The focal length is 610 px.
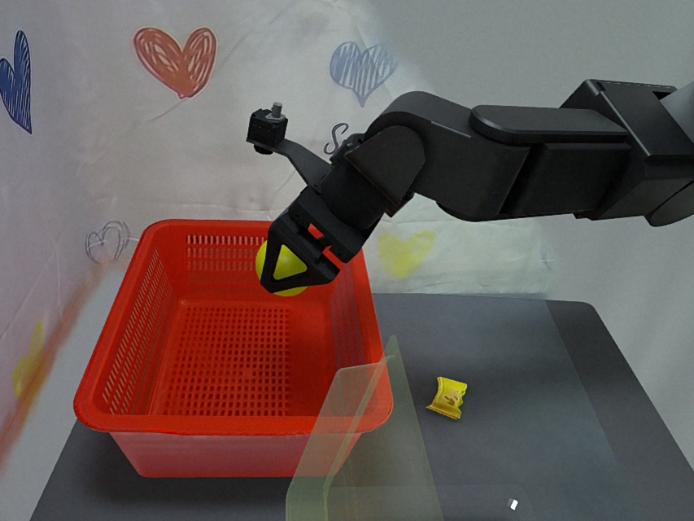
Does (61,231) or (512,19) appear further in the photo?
(512,19)

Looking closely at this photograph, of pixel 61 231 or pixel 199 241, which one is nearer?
pixel 61 231

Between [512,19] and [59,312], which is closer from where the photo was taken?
[59,312]

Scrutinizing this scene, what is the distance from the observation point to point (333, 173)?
0.489m

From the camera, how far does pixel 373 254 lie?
797 mm

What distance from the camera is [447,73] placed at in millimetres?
684

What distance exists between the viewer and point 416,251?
2.638 feet

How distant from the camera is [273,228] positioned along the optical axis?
48.2 cm

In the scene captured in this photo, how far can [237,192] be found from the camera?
72.2cm

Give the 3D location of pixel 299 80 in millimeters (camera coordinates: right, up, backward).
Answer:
(-52, 198, -665)

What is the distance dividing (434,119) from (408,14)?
10.47 inches

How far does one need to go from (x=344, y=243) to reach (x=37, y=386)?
1.071 ft

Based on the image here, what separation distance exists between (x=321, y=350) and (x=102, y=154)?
329 millimetres

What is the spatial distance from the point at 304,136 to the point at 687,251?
52.9 centimetres

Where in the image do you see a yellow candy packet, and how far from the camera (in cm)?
[454,391], 65.5 cm

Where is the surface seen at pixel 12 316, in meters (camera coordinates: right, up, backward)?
(-0.277, -0.046, -0.492)

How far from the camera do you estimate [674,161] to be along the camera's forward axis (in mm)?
518

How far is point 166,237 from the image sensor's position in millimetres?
722
